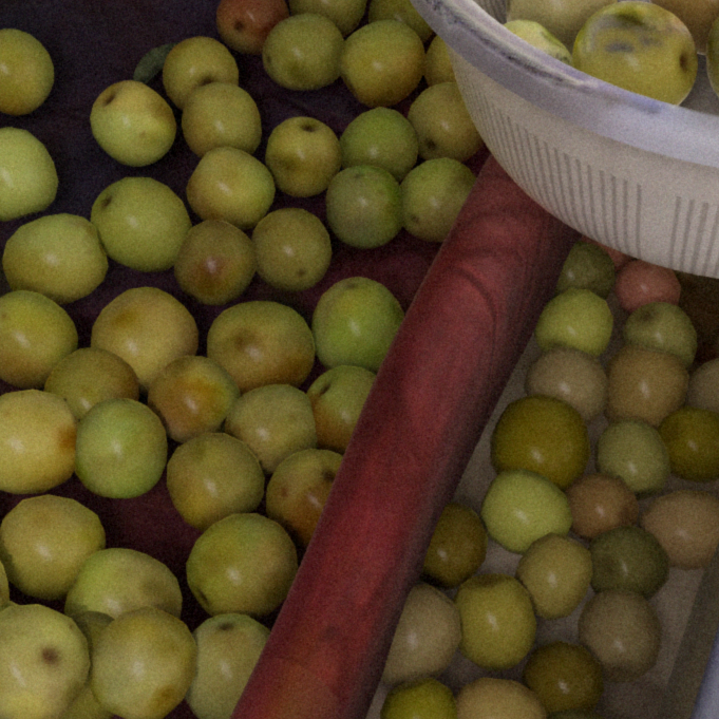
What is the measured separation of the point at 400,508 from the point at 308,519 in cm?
6.3

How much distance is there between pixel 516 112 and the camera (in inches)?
18.54

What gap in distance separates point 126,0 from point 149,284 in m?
0.183

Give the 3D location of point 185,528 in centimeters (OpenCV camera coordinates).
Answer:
(-6.0, 5.8, 53.5)

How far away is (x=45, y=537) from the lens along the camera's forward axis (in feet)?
1.605

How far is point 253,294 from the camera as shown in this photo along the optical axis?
0.612 metres

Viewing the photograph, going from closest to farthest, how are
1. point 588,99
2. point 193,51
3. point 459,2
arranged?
point 588,99 → point 459,2 → point 193,51

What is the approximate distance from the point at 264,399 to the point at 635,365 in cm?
14.0

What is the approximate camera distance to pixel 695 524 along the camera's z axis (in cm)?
53.5

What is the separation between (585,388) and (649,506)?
0.167 feet

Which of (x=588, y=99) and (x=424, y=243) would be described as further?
(x=424, y=243)

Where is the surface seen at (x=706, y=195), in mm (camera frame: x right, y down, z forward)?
(100, -47, 449)

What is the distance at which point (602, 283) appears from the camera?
0.615m

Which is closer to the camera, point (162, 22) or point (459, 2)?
point (459, 2)

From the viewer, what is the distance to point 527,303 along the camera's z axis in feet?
1.836

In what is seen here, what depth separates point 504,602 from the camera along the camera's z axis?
50.5 cm

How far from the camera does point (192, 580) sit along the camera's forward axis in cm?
48.7
